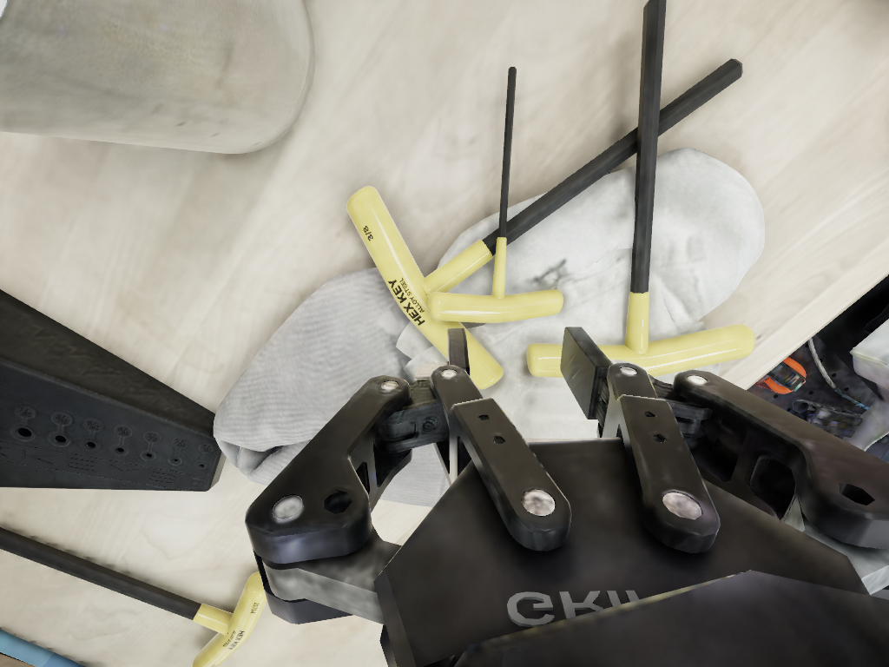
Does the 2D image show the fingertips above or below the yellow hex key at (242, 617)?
above
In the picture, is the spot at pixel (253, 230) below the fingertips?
no
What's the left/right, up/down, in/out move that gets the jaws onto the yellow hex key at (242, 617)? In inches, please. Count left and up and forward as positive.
7.7, -10.8, 1.9
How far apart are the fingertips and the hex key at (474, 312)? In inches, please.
1.7
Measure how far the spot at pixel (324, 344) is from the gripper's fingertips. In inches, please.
4.4
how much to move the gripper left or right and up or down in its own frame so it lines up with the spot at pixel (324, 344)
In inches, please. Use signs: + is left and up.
3.8, -0.9
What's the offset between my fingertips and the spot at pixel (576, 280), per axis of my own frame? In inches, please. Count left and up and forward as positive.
-1.8, 0.5, 2.3
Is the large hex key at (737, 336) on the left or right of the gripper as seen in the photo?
right
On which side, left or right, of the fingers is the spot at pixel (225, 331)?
left
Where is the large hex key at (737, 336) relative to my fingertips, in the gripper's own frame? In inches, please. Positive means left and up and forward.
-5.4, -0.7, 1.9
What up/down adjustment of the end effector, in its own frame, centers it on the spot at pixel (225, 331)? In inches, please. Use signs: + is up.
-1.1
